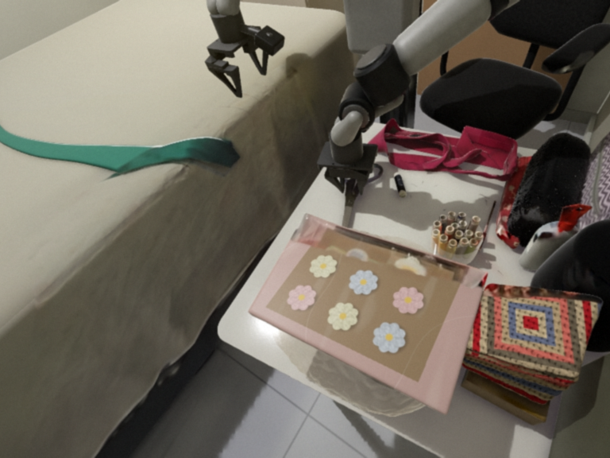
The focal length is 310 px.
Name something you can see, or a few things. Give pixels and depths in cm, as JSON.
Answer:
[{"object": "teal fabric strip", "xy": [129, 153], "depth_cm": 84.2}, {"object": "office chair", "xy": [503, 102], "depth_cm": 109.4}, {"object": "pink flowered packet", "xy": [418, 334], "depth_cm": 33.6}, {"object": "magenta fabric", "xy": [483, 143], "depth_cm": 64.2}]

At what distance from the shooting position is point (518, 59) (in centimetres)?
151.5

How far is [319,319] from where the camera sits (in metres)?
0.37

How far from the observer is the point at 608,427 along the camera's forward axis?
25.6cm

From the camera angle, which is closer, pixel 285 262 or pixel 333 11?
pixel 285 262

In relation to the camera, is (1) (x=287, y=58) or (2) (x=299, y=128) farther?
(2) (x=299, y=128)

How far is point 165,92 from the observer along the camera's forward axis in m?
1.01

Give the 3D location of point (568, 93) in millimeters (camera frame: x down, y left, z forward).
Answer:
(-456, -888, 969)

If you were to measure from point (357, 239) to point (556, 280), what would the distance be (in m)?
0.26

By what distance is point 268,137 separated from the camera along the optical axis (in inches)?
39.30

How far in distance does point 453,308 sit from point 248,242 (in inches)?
34.49

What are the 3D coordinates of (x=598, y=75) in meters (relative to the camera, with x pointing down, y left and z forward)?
(-0.746, -1.433, 1.387)

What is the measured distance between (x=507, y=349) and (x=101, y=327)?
33.30 inches

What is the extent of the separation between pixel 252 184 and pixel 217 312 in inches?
20.86

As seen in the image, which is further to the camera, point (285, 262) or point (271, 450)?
point (271, 450)

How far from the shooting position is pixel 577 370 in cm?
27.6

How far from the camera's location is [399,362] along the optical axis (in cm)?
32.4

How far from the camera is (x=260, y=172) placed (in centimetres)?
103.1
